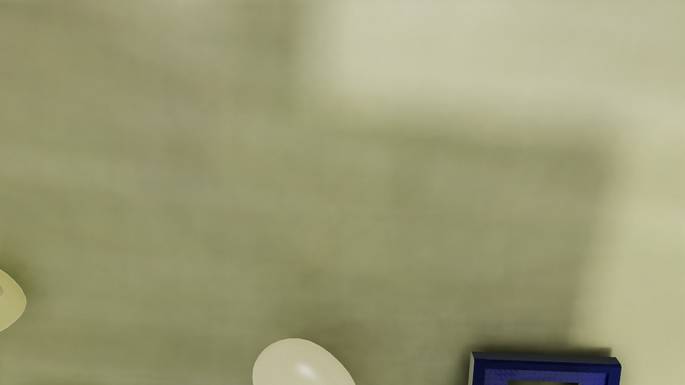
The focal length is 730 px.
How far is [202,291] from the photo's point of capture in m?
0.125

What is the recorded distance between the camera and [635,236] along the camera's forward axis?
12.0cm

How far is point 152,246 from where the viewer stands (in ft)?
0.398

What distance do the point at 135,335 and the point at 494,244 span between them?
0.064 m

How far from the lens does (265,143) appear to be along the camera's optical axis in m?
0.114

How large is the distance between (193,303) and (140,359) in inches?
0.62

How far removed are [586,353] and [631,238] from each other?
0.023m

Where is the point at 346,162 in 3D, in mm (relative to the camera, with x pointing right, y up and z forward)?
(1, 5, 115)

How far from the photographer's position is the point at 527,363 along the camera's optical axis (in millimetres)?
125

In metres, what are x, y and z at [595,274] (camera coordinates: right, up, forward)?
(0.042, -0.014, 0.123)

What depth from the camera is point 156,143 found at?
114 millimetres

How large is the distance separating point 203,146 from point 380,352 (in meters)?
0.048

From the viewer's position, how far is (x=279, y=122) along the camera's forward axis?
0.112m

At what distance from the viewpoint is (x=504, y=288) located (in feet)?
0.408

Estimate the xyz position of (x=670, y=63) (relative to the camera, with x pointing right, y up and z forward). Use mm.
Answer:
(48, 19, 108)

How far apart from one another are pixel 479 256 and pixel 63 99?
2.76 inches

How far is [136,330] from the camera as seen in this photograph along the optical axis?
12.8cm

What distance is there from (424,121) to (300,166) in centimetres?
2.0
